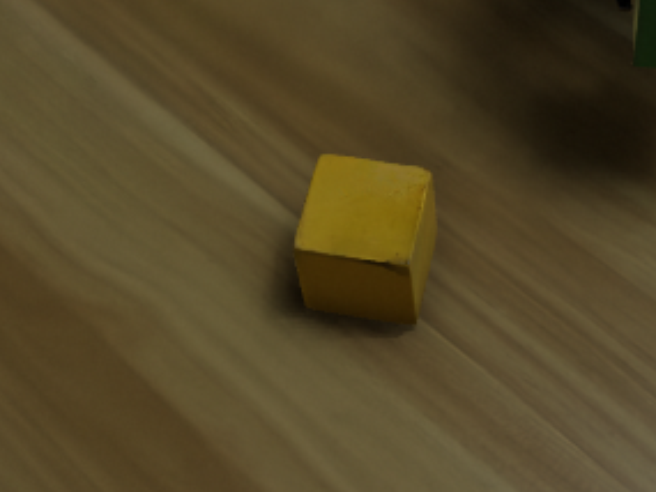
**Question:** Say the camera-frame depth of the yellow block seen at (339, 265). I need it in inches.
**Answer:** 17.9 inches

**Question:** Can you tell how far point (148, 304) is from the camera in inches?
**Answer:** 19.5 inches

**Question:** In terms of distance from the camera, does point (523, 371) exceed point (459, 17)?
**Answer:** no

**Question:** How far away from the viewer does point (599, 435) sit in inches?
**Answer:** 17.8 inches

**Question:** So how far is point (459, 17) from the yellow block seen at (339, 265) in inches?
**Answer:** 5.5 inches

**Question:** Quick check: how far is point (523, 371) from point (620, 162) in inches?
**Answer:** 3.5 inches

